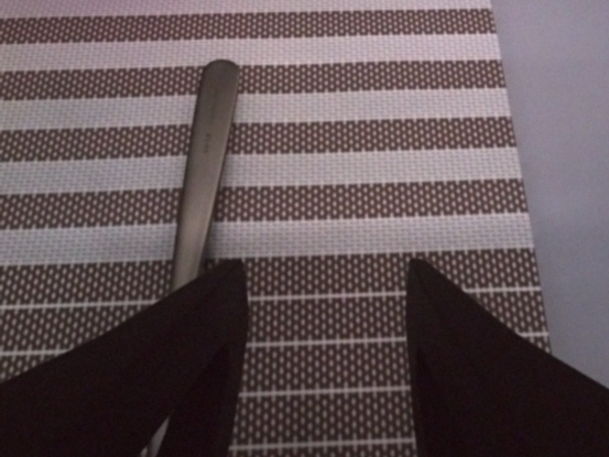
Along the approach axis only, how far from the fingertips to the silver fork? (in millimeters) 60mm
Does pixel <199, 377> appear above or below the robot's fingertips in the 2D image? below
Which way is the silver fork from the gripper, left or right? left
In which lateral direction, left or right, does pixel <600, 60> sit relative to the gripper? right
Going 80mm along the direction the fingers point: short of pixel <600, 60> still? yes
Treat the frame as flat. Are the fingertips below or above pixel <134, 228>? below
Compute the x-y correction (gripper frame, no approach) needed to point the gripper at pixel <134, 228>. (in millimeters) 62mm left and 22mm down
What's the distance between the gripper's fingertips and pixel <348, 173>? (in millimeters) 70mm
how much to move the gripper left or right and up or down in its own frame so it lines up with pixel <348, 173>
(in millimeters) 3mm right and 11mm down
